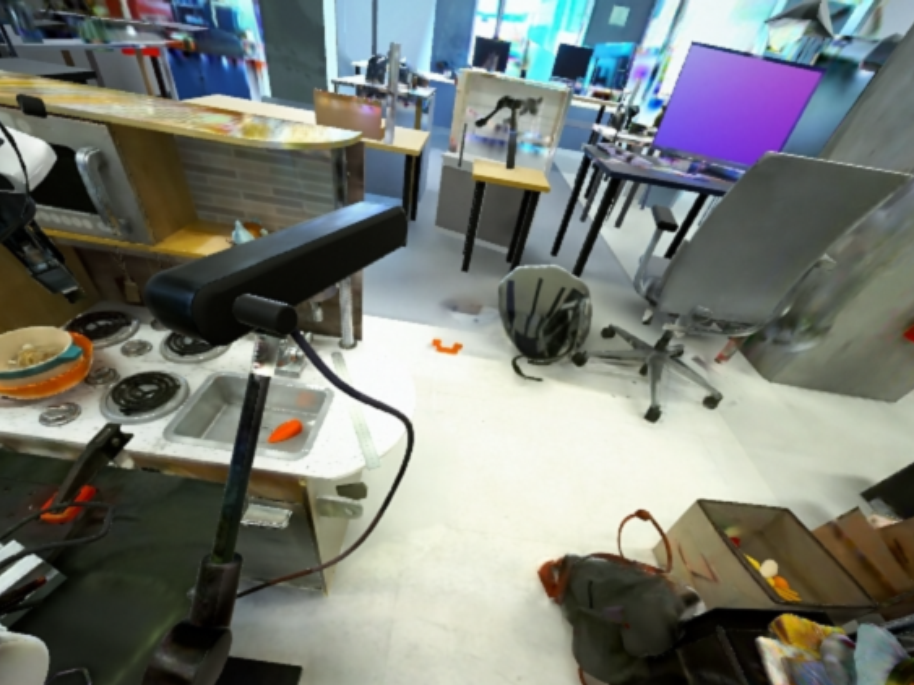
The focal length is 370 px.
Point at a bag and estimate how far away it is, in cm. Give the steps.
Pixel: (653, 596)
Edge pixels: (573, 652), (696, 591)
Size in the image = √((696 − 573)² + (652 − 591)²) = 137 px
True size ≈ 28.8 cm
Depth = focal length × true size / size in the image = 370 × 28.8 / 137 = 77.8 cm
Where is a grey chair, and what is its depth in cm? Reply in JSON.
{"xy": [760, 249], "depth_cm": 127.7}
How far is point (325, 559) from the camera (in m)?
0.875
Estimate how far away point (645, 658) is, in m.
0.802
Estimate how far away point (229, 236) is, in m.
0.662
